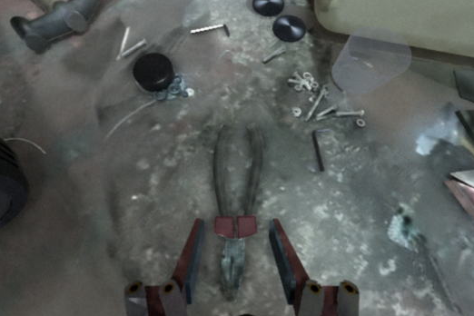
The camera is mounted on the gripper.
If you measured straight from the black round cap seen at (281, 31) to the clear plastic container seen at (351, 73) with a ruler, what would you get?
Somewhere around 0.112 m.
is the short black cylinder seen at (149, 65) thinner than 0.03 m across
No
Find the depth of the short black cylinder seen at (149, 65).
Close to 0.213 m.
